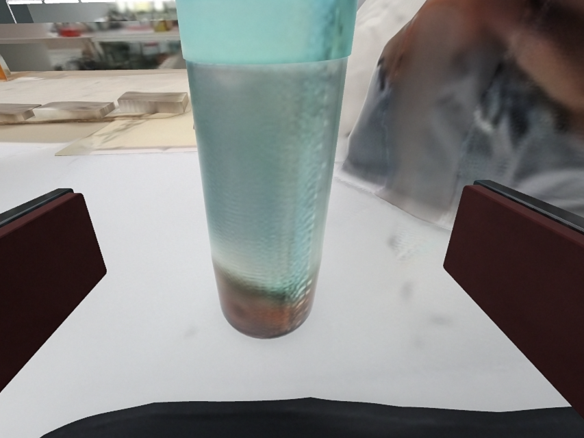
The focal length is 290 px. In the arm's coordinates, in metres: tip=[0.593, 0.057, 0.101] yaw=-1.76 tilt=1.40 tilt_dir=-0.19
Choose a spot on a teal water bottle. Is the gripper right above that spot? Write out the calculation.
Teal water bottle: at (265, 248)
Going straight down, the gripper lands at: (277, 430)
Error right in the image ≈ -0.005 m
Error up in the image ≈ 0.051 m
Image right, in the arm's axes = (cos(yaw), sin(yaw)) = (cos(-1.76), sin(-1.76)) = (-0.188, -0.982)
Image up, in the arm's axes = (-sin(yaw), cos(yaw)) = (0.982, -0.188)
Move = error right · image right + error up · image up = -0.005 · (-0.188, -0.982) + 0.051 · (0.982, -0.188) = (0.051, -0.005) m
Target = tip + move = (0.593, 0.057) + (0.051, -0.005) = (0.644, 0.052) m
Distance to move = √(0.051² + (-0.005)²) = 0.051 m
Lined up (within 0.02 m)? 0.051 ≥ 0.02, so no
